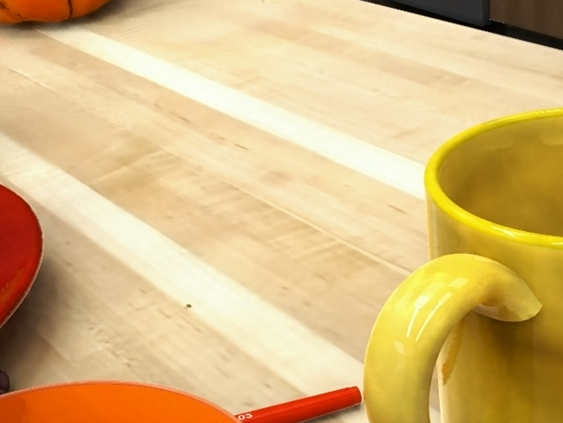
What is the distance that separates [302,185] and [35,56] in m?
0.321

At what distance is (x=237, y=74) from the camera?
701mm

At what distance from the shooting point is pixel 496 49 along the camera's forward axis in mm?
694

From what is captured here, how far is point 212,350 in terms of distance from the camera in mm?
413

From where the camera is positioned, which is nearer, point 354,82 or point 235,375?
point 235,375

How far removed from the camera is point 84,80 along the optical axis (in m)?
0.721

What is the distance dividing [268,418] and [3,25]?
59.1cm

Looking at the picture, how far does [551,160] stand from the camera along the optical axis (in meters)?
0.327

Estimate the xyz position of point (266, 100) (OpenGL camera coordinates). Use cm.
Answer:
(-0.9, 6.6, -65.2)

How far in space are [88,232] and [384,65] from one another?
0.830 ft

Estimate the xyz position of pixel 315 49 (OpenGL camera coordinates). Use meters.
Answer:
(0.023, 0.108, -0.732)

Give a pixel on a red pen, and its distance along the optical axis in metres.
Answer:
[344,398], 0.367 metres

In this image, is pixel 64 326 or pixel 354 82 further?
pixel 354 82

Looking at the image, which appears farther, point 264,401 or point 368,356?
point 264,401

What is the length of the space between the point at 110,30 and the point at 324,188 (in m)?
0.350

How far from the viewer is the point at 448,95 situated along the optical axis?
0.628m

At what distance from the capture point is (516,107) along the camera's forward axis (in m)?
0.602

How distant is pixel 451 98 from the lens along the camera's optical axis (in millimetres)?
624
